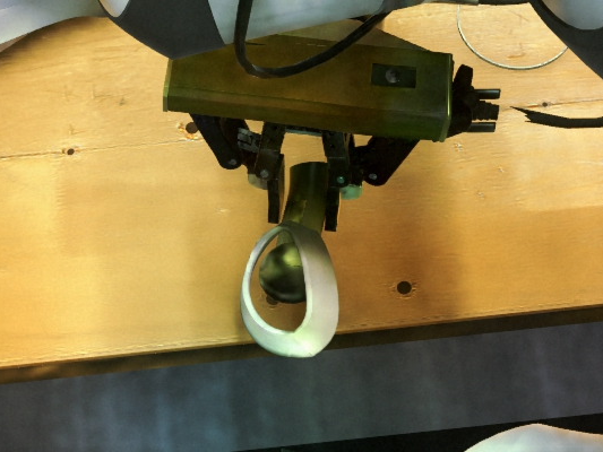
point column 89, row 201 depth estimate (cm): 105
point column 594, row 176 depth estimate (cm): 106
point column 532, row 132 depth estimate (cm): 107
